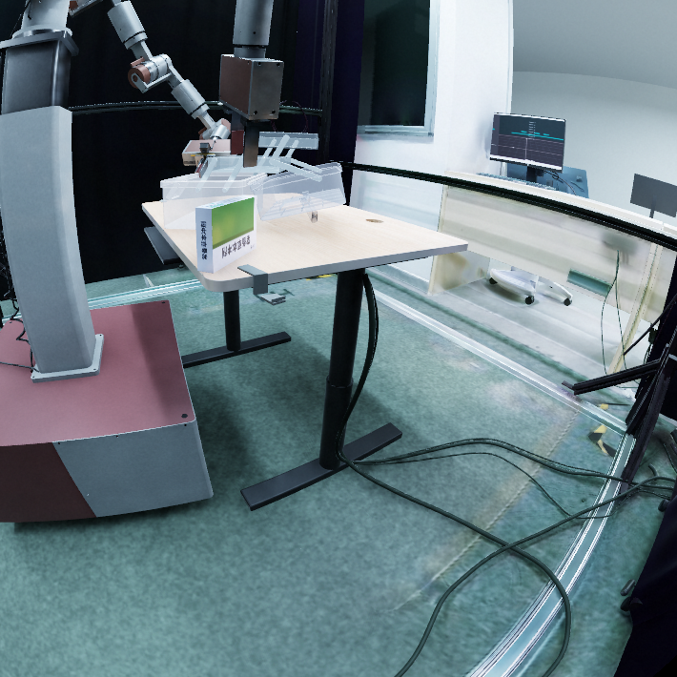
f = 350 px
### What's nearer the camera in this picture, point [245, 333] or the clear plastic storage box near [297, 198]? Answer in a sentence.
Comparing point [245, 333] with the clear plastic storage box near [297, 198], the nearer to the camera is the clear plastic storage box near [297, 198].

### If you measured from the camera, how much farther would point [366, 227] be than point [125, 462]? Report lengths in centimeters. Answer in a sentence.
Depth-wise, point [366, 227] exceeds point [125, 462] by 21.4 centimeters.

### Which of point [532, 226] and point [115, 397] is at the front, depth-wise? Answer in a sentence.
For point [532, 226] versus point [115, 397], closer to the camera is point [115, 397].

### How far does point [398, 590] lie from the point of view of this shot? Report lengths in centimeters. Answer in a sentence.
Looking through the camera, point [398, 590] is about 62.1 centimeters away.

